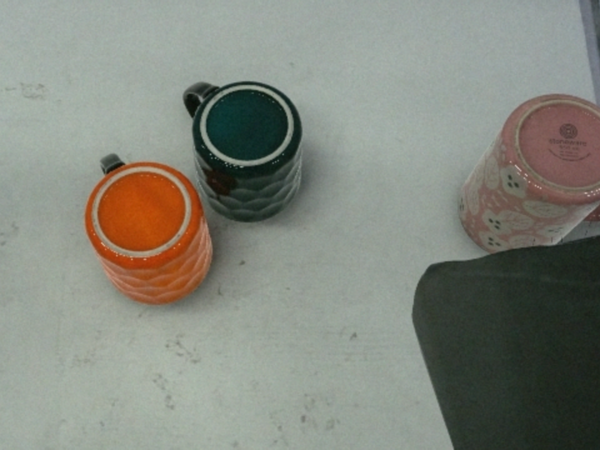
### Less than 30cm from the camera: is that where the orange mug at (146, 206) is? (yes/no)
no

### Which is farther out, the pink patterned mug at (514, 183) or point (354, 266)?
point (354, 266)

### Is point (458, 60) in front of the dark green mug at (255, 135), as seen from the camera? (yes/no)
no

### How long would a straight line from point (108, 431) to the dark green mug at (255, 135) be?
approximately 24.6cm

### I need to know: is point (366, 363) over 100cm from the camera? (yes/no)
no

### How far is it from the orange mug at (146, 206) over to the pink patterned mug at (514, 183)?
approximately 25.6cm

